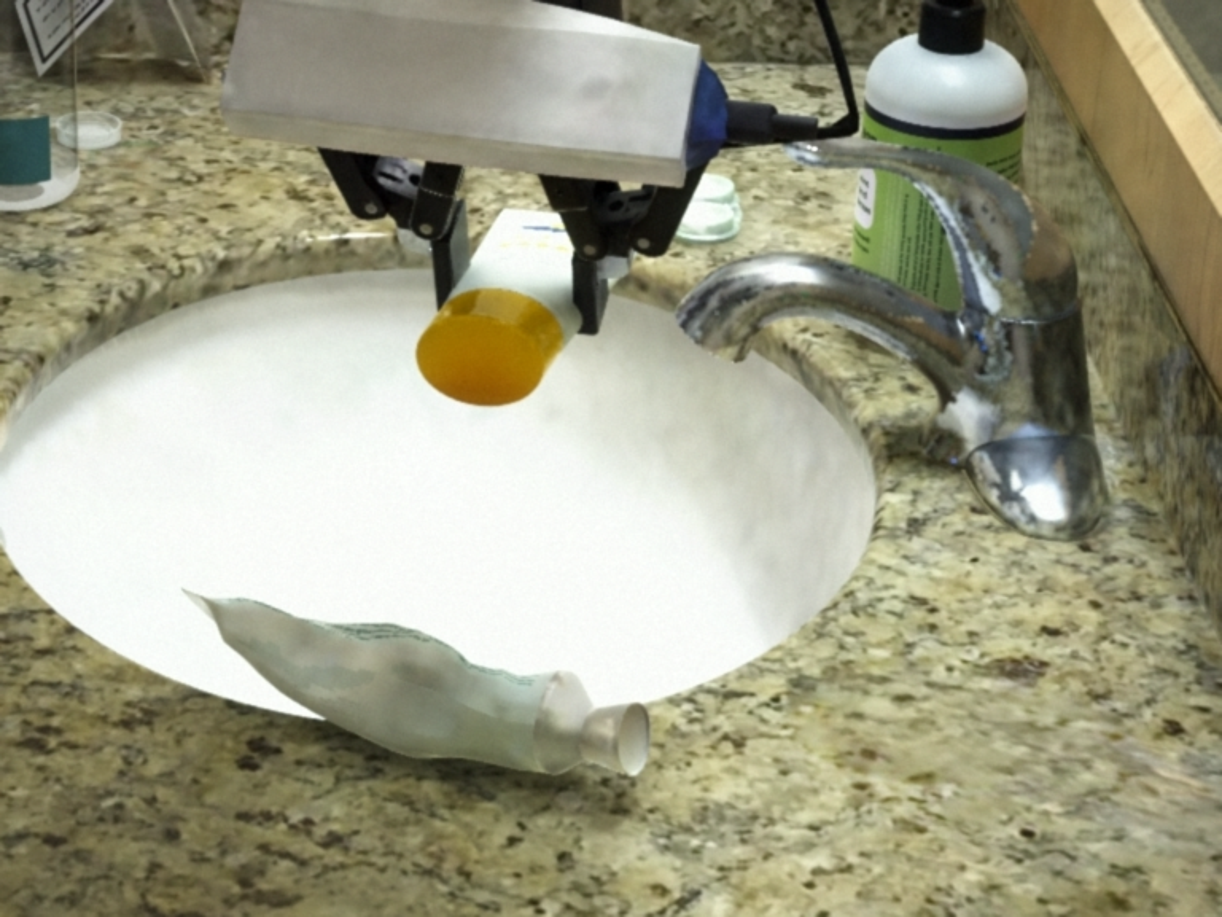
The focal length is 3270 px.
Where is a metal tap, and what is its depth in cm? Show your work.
Location: (1033, 481)
Opposite edges: (767, 251), (1097, 444)
Apparent size = √((1097 − 767)² + (444 − 251)²) = 382 px
Actual size ≈ 15.2 cm
Distance from the camera = focal length × actual size / apparent size = 3270 × 15.2 / 382 = 130.1 cm
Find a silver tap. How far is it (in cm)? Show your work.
Location: (980, 209)
Opposite edges: (863, 138), (1071, 308)
Apparent size = √((1071 − 863)² + (308 − 138)²) = 269 px
Actual size ≈ 10.5 cm
Distance from the camera = focal length × actual size / apparent size = 3270 × 10.5 / 269 = 127.6 cm
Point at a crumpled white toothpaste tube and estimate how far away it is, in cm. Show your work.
Location: (395, 691)
Opposite edges: (365, 738), (397, 624)
Apparent size = √((397 − 365)² + (738 − 624)²) = 118 px
Actual size ≈ 4.0 cm
Distance from the camera = focal length × actual size / apparent size = 3270 × 4.0 / 118 = 110.8 cm
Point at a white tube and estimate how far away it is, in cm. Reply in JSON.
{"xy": [489, 316], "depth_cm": 103.7}
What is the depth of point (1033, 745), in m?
1.104
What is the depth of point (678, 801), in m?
1.064
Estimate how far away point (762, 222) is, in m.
1.504
